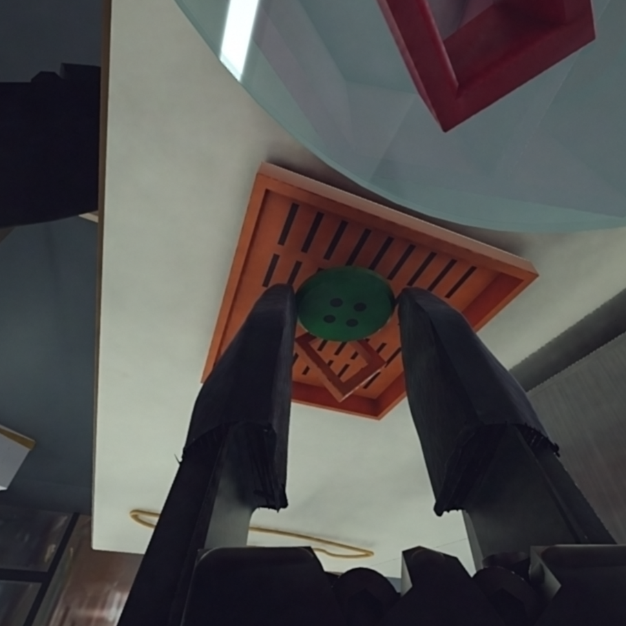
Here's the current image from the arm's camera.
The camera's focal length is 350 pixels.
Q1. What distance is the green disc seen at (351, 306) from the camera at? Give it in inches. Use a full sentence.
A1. Looking through the camera, the green disc seen at (351, 306) is about 4.0 inches away.

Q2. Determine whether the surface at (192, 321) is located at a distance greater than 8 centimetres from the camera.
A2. Yes.

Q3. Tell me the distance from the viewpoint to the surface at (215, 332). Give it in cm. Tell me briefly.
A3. The surface at (215, 332) is at a depth of 13.2 centimetres.

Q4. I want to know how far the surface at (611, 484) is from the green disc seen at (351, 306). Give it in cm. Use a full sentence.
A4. The distance of the surface at (611, 484) from the green disc seen at (351, 306) is about 10.4 centimetres.

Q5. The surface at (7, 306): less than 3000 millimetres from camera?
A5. Yes.

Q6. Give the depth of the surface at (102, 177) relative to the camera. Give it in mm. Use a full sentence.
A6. The distance from the camera to the surface at (102, 177) is 106 millimetres.

